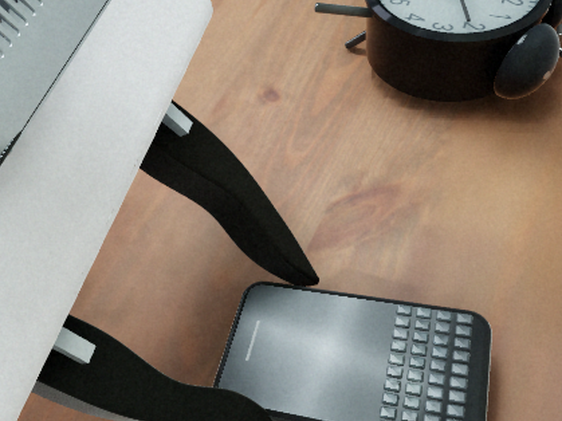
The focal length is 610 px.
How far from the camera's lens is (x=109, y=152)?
0.582 ft

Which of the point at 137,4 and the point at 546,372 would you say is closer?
the point at 137,4

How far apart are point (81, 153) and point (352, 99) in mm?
211

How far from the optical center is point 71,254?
160 mm

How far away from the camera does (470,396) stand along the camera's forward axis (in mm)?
214

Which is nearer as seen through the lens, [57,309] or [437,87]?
[57,309]

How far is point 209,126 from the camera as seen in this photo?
357mm

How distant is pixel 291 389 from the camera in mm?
225

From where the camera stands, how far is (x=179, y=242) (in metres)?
0.31

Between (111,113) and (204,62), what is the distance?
0.734 ft

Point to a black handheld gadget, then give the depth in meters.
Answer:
[356,382], 0.223 meters

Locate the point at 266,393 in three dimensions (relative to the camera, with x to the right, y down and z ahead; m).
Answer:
(-0.006, 0.068, 0.225)

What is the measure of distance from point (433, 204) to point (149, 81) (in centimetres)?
15.9

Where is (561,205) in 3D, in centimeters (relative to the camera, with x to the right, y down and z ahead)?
(13.0, -0.2, 28.5)

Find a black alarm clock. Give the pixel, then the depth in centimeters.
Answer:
(432, 38), 29.5 centimeters

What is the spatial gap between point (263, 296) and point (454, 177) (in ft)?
0.39

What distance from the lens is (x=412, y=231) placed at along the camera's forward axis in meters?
0.29

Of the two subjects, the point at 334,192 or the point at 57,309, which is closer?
the point at 57,309

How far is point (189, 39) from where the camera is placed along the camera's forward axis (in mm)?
215
